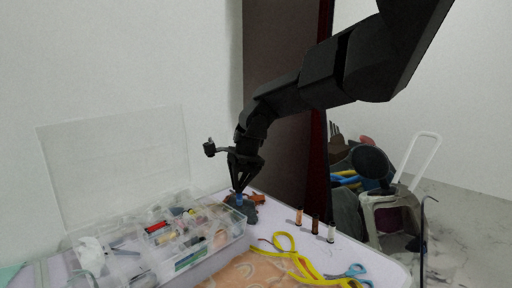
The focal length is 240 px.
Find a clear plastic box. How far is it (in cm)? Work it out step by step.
Position in the image: (92, 161)
Opposite edges: (126, 111), (164, 283)
Size in pixels = √((164 - 126)² + (283 - 111)²) = 176 px
Actual size ≈ 41.9 cm
Distance = focal length × actual size / size in pixels = 240 × 41.9 / 176 = 57.1 cm
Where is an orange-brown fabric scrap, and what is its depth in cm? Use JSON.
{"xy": [261, 199], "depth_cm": 80.1}
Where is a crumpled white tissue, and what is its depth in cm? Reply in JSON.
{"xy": [90, 253], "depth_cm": 51.5}
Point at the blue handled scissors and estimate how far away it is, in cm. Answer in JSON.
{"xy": [351, 272], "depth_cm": 51.2}
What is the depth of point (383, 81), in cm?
35.4
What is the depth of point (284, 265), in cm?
53.4
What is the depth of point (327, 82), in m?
0.400
